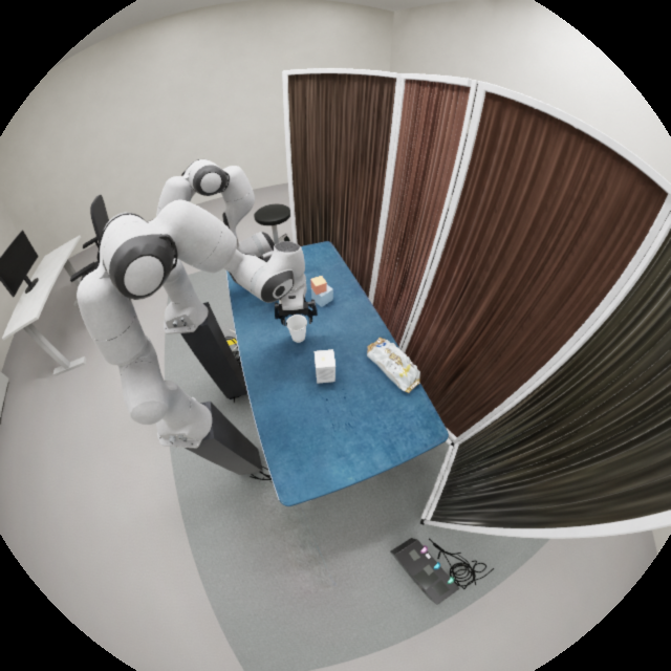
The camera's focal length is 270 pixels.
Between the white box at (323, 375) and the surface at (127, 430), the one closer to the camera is the white box at (323, 375).
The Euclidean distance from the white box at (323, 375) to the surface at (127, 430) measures 163.8 centimetres.
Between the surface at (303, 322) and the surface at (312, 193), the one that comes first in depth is the surface at (303, 322).
